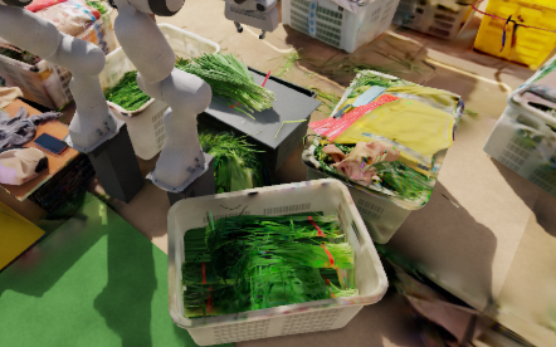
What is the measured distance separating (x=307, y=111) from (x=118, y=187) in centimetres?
92.7

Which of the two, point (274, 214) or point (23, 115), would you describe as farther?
point (23, 115)

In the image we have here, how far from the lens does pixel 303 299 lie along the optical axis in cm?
125.3

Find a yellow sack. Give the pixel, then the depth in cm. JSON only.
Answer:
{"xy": [434, 121], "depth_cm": 164.0}

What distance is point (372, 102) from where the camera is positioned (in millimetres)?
1697

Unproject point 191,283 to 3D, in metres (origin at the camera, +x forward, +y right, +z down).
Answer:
(1.313, -0.303, 0.390)

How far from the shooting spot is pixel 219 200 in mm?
1393

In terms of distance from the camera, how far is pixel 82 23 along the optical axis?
80.39 inches

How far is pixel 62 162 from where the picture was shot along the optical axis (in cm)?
155.1

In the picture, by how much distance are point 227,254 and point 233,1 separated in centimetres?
83.0

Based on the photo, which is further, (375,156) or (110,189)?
(110,189)

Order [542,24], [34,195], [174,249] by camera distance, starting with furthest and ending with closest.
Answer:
1. [542,24]
2. [34,195]
3. [174,249]

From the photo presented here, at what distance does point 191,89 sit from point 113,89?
1.209m

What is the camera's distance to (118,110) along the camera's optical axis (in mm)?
1663

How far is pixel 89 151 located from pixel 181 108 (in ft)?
1.738

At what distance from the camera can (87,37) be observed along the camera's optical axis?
212.3cm

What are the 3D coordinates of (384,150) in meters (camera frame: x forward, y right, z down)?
(1.464, 0.371, -0.081)

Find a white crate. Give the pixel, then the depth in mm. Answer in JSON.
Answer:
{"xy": [263, 203], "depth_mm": 1464}

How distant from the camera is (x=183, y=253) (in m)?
1.395
